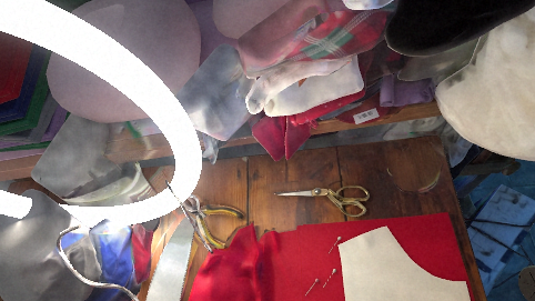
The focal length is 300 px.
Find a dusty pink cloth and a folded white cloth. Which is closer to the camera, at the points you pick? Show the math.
Dusty pink cloth: pixel (319, 29), depth ≈ 36.0 cm
Folded white cloth: pixel (292, 89), depth ≈ 47.0 cm
Comparison: 36.0 < 47.0
Closer: dusty pink cloth
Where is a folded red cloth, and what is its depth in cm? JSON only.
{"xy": [286, 138], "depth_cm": 56.0}
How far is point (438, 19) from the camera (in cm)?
31.3
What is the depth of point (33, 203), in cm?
59.9
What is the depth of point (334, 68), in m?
0.40
